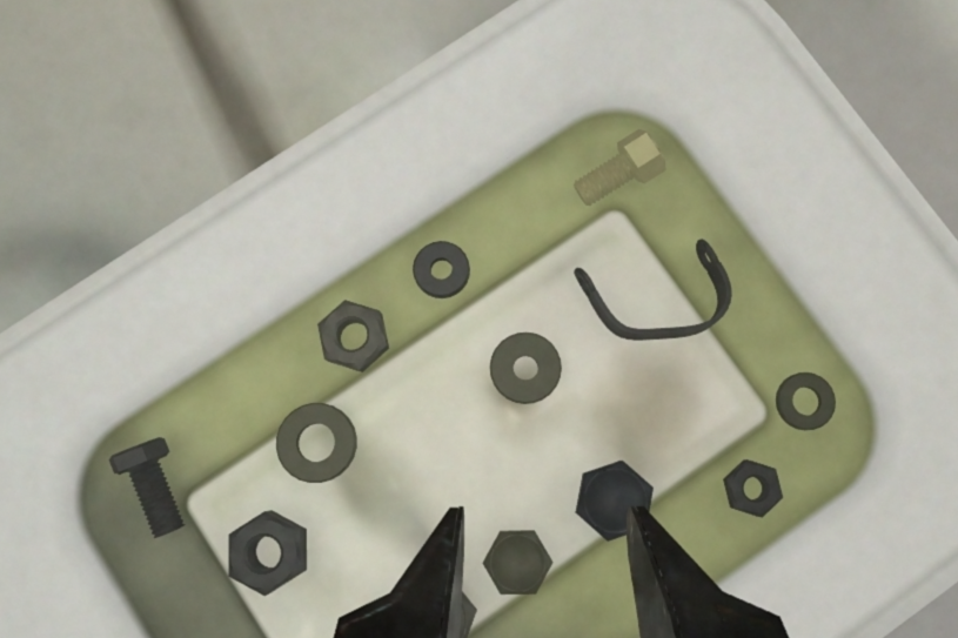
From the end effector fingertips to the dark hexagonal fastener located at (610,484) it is 2.2 inches.
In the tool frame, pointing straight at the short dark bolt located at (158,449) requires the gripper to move down.
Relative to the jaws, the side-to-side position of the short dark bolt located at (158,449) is 3.2 inches left.
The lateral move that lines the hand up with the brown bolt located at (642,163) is 1.0 inches right.
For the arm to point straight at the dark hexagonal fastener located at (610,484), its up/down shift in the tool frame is 0.9 inches down.
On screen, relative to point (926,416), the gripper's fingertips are lower.
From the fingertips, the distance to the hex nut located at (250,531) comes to 3.2 inches.
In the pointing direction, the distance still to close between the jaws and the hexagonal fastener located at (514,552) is 1.7 inches.
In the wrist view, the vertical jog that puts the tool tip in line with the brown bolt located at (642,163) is 1.4 inches up.
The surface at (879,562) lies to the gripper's right.
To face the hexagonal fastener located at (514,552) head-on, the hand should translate 0.2 inches left and 1.5 inches down.
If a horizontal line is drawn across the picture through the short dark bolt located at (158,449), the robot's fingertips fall below it.
